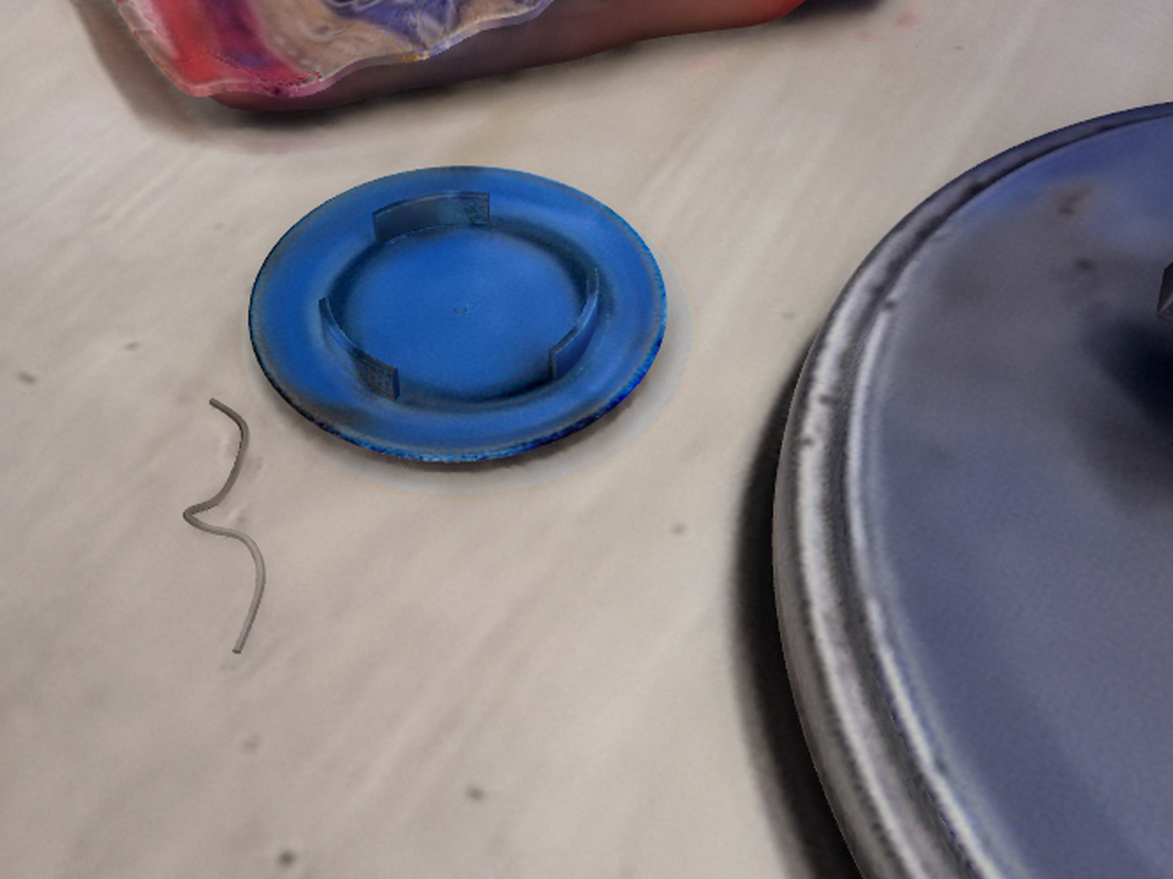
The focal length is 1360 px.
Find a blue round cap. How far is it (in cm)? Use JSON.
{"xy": [525, 277], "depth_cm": 20.9}
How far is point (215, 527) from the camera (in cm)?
17.7
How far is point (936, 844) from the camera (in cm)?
13.7
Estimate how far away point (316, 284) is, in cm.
20.6
